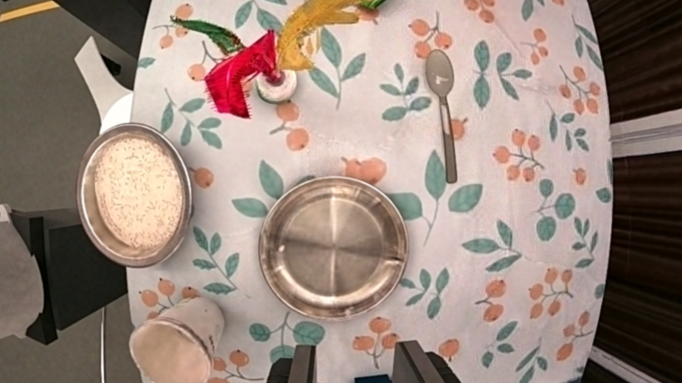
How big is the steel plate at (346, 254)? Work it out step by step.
Actual span ~ 13.9 cm
Edges: (261, 272), (405, 224)
Span in the image = sqrt((405 - 261)**2 + (272 - 224)**2) = 152 px
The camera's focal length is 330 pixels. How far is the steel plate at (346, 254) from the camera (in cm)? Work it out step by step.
Depth = focal length * actual span / span in the image = 330 * 13.9 / 152 = 30.2 cm
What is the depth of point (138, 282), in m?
0.289
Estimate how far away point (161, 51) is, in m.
0.311
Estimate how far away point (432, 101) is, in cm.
31.1
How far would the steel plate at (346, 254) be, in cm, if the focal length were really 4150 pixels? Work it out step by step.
Depth = focal length * actual span / span in the image = 4150 * 13.9 / 152 = 379.5 cm
